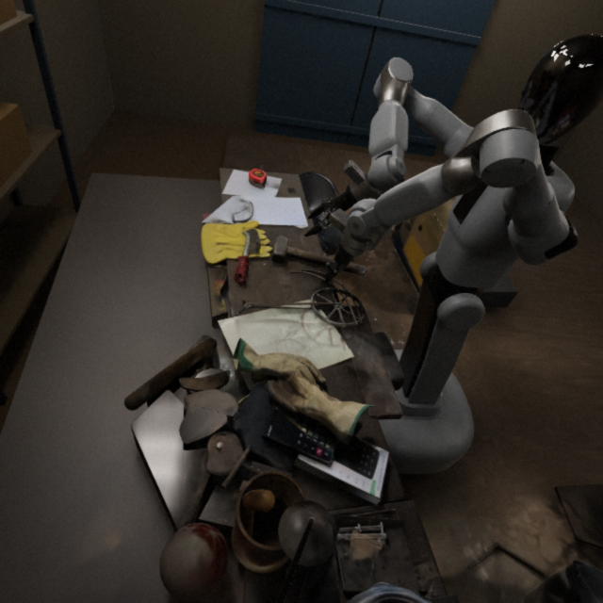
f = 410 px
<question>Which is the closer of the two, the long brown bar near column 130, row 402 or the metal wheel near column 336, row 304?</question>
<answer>the long brown bar</answer>
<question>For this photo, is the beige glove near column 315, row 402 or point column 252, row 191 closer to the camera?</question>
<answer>the beige glove near column 315, row 402</answer>
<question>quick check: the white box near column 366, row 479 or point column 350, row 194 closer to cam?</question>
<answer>the white box near column 366, row 479</answer>
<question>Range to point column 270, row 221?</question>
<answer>around 1464 mm</answer>
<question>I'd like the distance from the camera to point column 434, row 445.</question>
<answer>around 1677 mm</answer>
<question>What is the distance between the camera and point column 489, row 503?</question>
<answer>around 1804 mm</answer>
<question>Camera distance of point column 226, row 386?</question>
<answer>around 956 mm</answer>
